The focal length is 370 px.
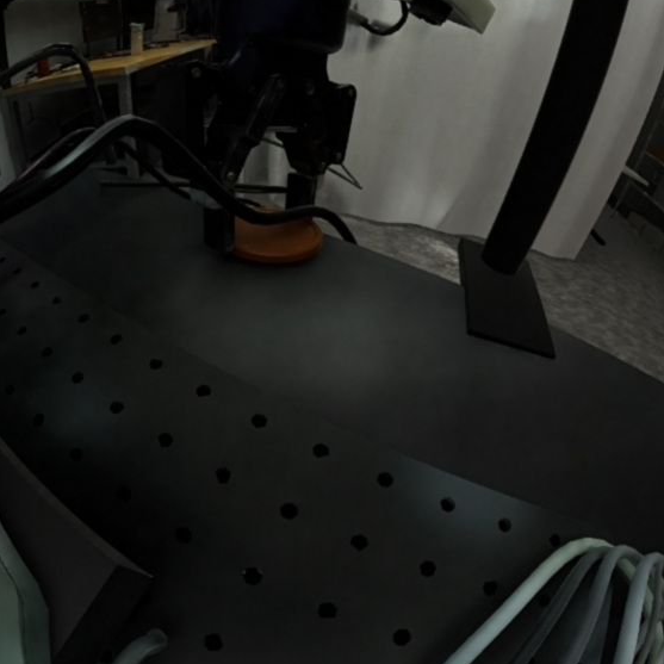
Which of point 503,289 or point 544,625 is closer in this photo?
point 544,625

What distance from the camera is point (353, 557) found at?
0.10m

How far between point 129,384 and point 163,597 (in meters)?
0.08

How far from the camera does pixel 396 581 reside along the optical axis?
9.9 centimetres

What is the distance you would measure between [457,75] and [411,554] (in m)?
1.91

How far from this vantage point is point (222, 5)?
132mm

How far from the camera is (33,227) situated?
0.22 metres

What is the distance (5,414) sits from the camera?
10.8 cm

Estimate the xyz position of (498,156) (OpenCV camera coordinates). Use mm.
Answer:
(902, -935, 1692)

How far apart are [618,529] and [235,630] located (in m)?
0.17

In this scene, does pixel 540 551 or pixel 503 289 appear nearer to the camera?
pixel 540 551

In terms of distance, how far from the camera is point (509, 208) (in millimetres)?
213

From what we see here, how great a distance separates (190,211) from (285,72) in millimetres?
125

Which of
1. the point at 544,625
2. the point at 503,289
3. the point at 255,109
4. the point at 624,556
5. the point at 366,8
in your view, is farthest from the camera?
the point at 366,8

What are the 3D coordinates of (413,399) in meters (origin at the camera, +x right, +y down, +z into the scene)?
(0.037, 0.031, 0.163)

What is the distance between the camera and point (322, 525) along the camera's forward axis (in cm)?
11.0

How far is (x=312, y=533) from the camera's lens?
0.11 meters

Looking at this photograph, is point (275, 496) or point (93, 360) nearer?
point (275, 496)

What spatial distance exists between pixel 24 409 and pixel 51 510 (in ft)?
0.28

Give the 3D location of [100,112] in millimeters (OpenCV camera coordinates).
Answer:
(-170, -162, 201)

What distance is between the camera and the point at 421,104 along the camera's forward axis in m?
1.47

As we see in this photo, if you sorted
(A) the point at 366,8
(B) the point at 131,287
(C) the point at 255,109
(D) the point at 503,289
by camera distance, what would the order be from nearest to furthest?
(C) the point at 255,109, (B) the point at 131,287, (D) the point at 503,289, (A) the point at 366,8

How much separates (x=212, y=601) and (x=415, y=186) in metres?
2.01
